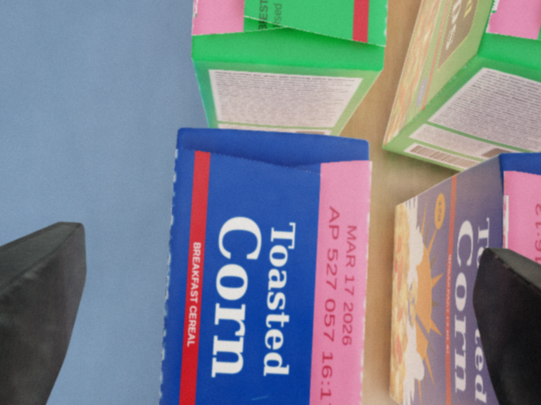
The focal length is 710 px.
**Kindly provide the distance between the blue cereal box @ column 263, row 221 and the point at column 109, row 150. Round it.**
about 18 cm

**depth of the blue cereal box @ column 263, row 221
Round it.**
about 16 cm

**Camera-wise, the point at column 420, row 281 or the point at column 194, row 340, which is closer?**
the point at column 194, row 340

